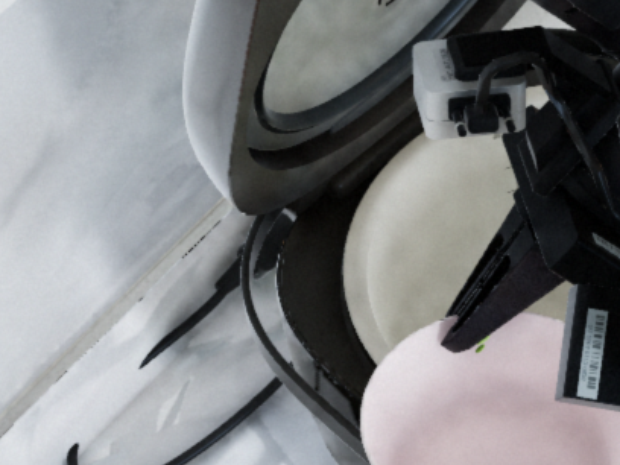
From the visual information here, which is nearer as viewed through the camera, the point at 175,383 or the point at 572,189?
the point at 572,189

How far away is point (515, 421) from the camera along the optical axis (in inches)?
50.48

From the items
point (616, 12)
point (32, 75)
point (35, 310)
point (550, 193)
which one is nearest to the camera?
point (616, 12)

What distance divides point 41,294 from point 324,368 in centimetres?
19.7

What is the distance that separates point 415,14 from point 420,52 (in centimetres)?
21.1

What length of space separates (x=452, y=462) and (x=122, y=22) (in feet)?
1.016

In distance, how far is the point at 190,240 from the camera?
62.32 inches

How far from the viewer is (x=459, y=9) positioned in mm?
1424

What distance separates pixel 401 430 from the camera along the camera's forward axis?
1.273m

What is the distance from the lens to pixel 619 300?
1.128m

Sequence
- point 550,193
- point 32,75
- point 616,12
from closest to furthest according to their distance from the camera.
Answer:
point 616,12, point 550,193, point 32,75

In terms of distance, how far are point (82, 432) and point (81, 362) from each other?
0.043 meters

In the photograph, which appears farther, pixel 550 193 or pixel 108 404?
pixel 108 404

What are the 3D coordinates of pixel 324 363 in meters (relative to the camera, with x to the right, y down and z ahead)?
(0.007, 0.063, 1.368)

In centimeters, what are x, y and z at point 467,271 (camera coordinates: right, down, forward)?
(8.2, 2.0, 150.3)

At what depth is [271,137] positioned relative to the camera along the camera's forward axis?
134.7 centimetres

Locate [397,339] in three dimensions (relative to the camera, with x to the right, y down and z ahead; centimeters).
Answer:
(4.5, 5.5, 146.6)

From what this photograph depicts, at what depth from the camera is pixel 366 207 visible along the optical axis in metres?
1.414

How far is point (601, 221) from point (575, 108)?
0.050 meters

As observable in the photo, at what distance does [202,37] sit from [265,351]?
0.198 metres

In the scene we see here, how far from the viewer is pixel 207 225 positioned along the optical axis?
158.9 centimetres

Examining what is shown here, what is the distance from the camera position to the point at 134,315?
154.3 cm

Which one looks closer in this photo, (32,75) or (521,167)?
(521,167)
